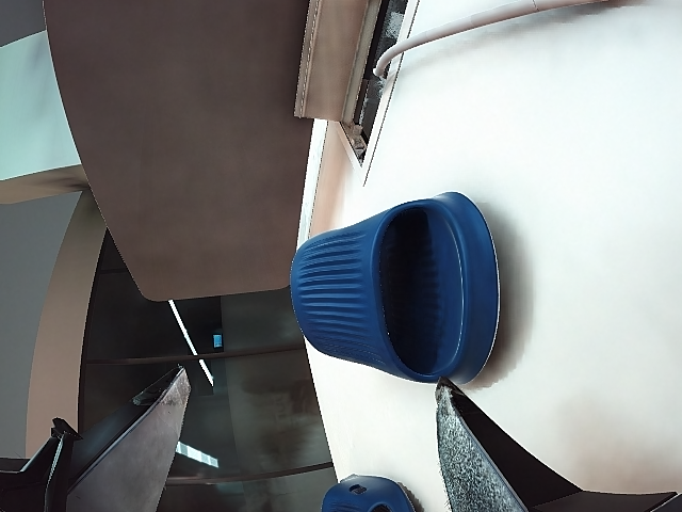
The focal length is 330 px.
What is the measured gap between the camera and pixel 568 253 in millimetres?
106

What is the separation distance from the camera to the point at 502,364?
145 mm

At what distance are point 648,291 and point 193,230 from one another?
0.536 m

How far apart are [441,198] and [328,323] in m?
0.108

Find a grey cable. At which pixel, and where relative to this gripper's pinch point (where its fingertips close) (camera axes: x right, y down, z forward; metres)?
(514, 13), offset (0.083, -0.145, -0.007)

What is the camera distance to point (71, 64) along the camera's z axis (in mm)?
226

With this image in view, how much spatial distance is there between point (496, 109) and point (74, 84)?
1.357 feet

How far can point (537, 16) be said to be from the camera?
0.094 m

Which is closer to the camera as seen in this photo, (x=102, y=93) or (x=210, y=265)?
(x=102, y=93)

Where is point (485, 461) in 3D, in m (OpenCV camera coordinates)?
(0.035, 0.049, 0.062)

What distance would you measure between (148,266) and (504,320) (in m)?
0.567

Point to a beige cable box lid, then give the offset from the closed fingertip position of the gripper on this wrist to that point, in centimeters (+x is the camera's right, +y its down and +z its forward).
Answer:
(333, 83), offset (0.3, -23.3, 21.9)

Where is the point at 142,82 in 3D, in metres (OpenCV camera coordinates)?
(-0.223, -0.194, 0.281)

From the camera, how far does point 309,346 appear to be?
0.687 meters

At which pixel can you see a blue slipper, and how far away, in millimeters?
(370, 271), 169 millimeters

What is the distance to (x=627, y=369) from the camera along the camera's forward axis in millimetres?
78

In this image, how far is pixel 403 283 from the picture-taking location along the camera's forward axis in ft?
0.698

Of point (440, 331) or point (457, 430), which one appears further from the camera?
point (440, 331)

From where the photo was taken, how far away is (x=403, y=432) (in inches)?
10.25

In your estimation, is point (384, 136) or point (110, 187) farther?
point (110, 187)
